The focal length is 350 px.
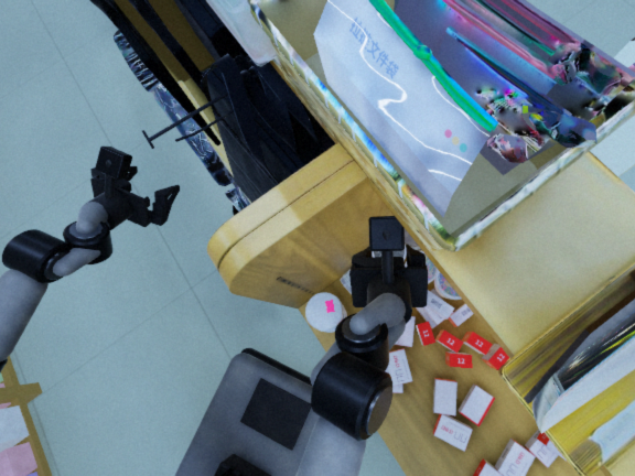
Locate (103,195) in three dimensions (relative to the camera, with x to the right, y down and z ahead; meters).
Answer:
(-0.360, -0.072, 0.642)

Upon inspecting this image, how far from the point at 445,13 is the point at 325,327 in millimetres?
423

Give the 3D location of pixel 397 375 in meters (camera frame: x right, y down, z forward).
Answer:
(0.133, 0.226, 0.563)

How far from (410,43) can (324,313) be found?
38.3cm

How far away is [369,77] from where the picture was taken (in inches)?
12.14

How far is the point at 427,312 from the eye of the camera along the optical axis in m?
0.580

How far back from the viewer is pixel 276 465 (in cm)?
114.1

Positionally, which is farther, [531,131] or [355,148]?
[355,148]

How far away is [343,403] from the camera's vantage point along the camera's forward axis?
0.306 m

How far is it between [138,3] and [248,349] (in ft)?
3.566

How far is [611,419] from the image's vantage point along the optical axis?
0.830 ft

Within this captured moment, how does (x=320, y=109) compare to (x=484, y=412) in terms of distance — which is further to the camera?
(x=484, y=412)

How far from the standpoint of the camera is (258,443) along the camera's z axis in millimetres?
1171

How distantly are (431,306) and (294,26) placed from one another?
42.9 cm

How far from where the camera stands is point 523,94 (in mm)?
260

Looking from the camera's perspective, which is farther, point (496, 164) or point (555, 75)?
point (496, 164)

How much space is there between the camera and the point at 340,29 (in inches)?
12.55
